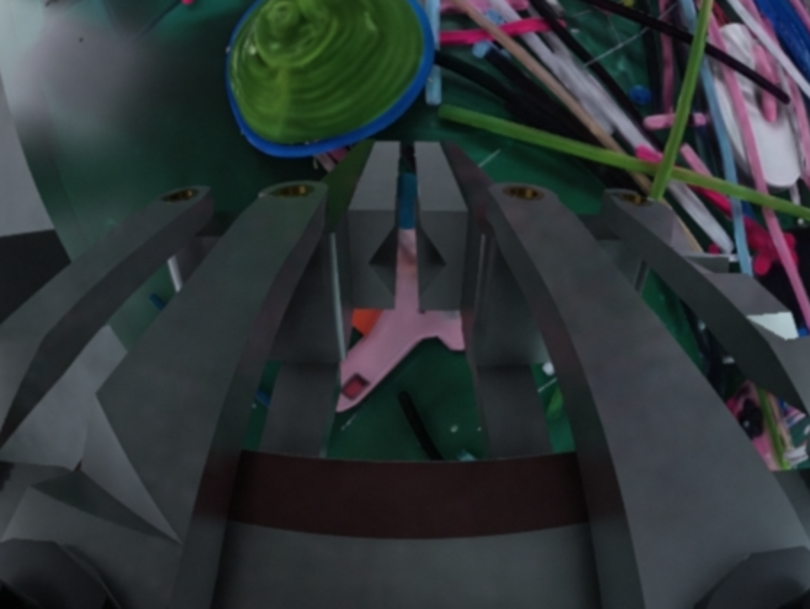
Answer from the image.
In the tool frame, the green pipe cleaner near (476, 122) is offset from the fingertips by 36 mm to the right, 6 mm up and 83 mm forward.
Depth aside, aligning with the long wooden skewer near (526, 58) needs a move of 63 mm to the right and 42 mm up.
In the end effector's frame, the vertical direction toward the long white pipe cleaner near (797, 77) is up.
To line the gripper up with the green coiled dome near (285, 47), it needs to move 55 mm to the left.
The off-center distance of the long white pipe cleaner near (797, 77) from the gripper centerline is 258 mm to the right.
